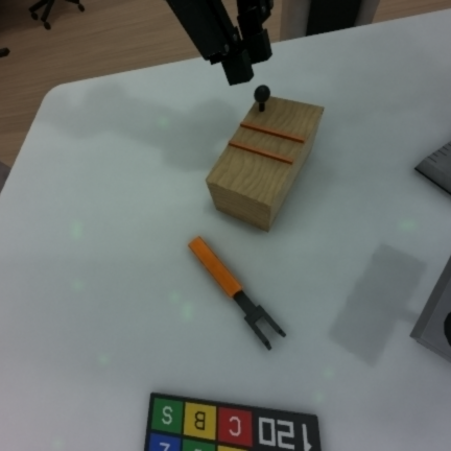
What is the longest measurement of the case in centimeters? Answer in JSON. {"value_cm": 11.0}
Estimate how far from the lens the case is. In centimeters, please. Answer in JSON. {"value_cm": 17.9}
